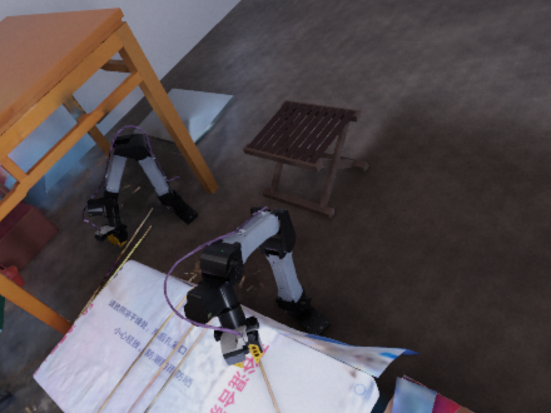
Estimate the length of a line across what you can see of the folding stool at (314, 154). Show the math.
Actual size ≈ 45.2 cm
Edge pixels: (256, 135), (365, 171)
Size in the image = √((365 - 256)² + (171 - 135)²) = 115 px
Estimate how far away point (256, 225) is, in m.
0.904
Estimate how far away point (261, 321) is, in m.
1.012
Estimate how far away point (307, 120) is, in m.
1.432
